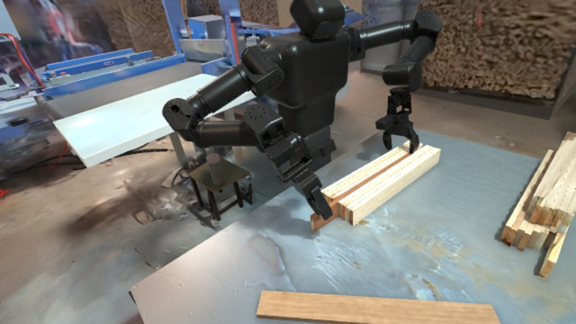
Of point x=30, y=292 and point x=364, y=37, the shallower in depth is point x=364, y=37.
Of point x=460, y=230 and point x=369, y=280, the shallower in depth is point x=369, y=280.
Of point x=205, y=263 and point x=128, y=97, the shallower in depth is point x=205, y=263.
Along the camera's viewing axis, point x=78, y=112 is 59.6 in out.
